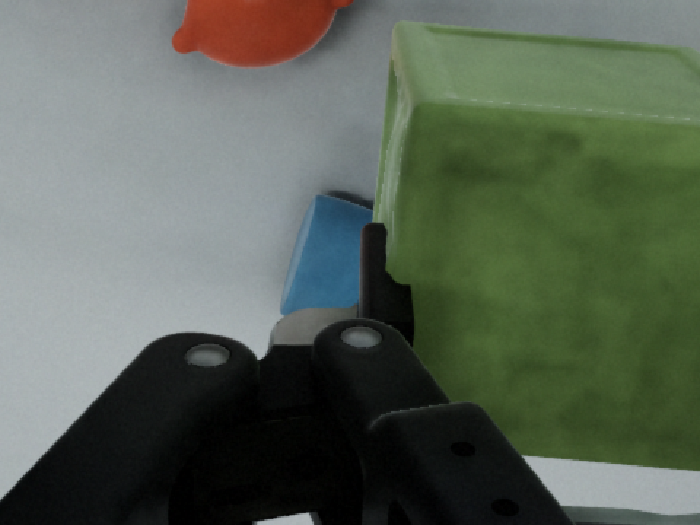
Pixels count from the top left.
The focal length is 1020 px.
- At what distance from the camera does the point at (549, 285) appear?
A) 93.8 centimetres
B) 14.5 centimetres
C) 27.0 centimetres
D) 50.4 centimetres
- B
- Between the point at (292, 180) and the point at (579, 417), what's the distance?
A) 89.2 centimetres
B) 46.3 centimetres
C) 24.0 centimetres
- C
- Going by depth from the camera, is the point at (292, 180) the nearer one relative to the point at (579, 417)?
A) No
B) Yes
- A
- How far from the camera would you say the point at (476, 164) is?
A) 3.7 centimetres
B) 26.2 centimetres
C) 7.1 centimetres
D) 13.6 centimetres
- D
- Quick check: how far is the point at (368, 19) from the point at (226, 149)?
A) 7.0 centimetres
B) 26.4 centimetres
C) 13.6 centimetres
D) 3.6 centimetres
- A
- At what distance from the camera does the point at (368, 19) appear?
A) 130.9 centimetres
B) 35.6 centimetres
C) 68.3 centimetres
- B
